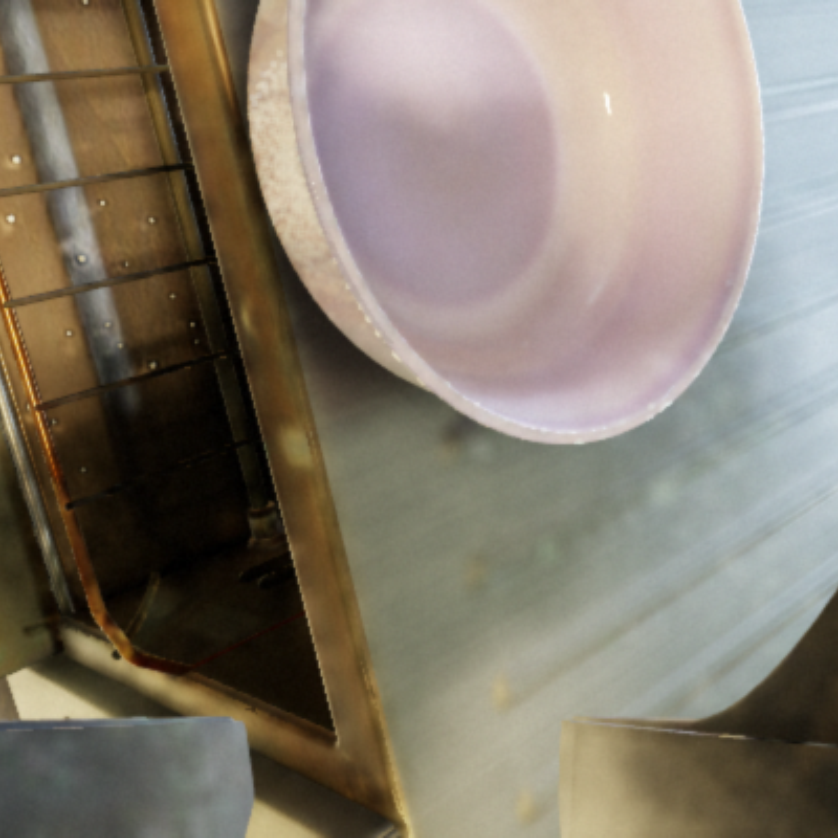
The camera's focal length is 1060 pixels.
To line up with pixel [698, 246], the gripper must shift right.
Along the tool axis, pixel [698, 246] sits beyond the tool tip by 13.4 centimetres.
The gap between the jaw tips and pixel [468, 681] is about 11.4 centimetres.
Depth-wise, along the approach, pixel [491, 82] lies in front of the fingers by 14.3 centimetres.
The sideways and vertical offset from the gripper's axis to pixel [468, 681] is 0.4 centimetres right and 6.8 centimetres down.
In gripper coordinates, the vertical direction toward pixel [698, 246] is up.
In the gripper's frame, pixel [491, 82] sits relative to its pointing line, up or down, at 4.8 centimetres up.
